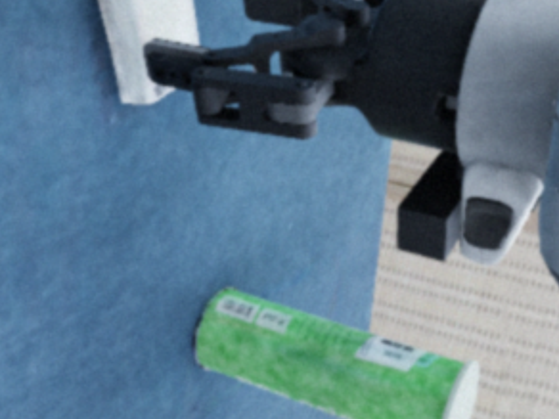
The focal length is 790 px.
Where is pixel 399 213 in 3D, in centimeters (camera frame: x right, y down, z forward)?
(5.7, 0.2, 37.3)

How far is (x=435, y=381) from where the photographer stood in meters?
0.510

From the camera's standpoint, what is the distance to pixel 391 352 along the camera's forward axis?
0.533 metres

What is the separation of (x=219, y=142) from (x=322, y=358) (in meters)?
0.169

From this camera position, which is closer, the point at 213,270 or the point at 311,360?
the point at 311,360

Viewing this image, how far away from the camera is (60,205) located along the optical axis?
441 mm

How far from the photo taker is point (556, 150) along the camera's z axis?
248 mm

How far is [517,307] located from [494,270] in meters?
0.072

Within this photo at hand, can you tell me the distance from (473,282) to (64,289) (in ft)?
3.258

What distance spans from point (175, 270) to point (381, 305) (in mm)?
900

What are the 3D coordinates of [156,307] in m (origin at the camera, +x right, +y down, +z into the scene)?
(-0.084, 0.067, 0.542)

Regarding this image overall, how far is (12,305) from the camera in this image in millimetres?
427

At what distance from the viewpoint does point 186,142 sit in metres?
0.529

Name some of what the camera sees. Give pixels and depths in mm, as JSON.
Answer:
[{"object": "green chips can", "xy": [368, 366], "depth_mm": 529}]

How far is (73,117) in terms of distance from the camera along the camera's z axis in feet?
1.426

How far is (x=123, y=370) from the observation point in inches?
20.71
